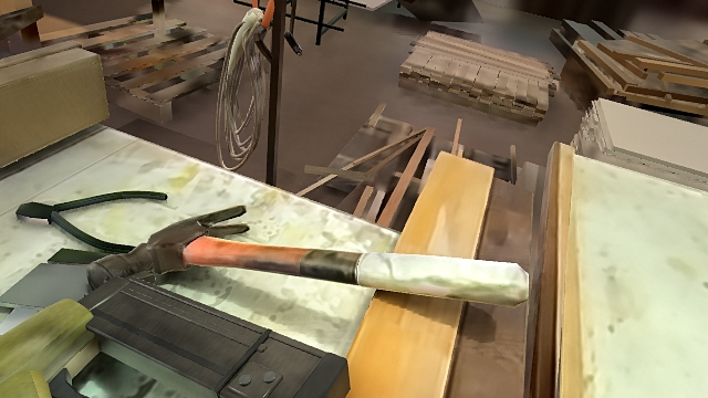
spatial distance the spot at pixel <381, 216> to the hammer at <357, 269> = 1350 mm.
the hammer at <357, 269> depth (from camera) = 307 mm.
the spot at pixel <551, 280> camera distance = 418 mm.
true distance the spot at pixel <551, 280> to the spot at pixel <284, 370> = 280 mm.
